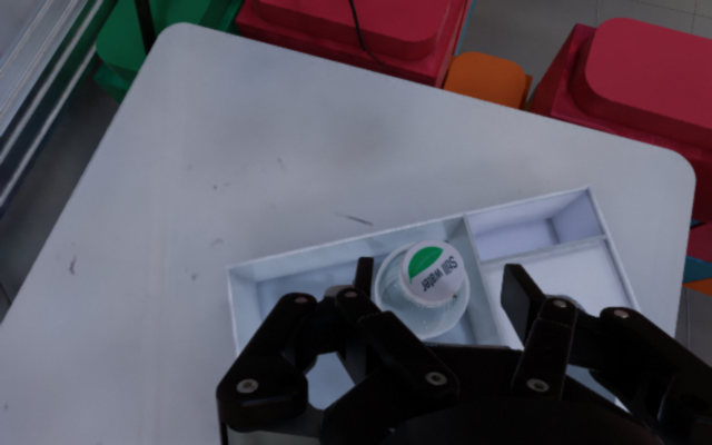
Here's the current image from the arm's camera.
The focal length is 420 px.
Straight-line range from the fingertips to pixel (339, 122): 28.3 cm.
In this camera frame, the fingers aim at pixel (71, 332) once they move down.
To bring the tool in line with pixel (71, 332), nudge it left.
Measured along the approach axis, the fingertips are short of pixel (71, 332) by 13.9 cm.
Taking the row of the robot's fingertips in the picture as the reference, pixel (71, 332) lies below it.
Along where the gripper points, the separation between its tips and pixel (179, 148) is 24.8 cm.
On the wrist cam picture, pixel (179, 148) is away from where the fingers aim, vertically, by 2.5 cm up.
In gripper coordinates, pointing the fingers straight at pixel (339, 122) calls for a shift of 7.5 cm left and 5.1 cm up.
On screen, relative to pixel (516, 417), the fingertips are higher.
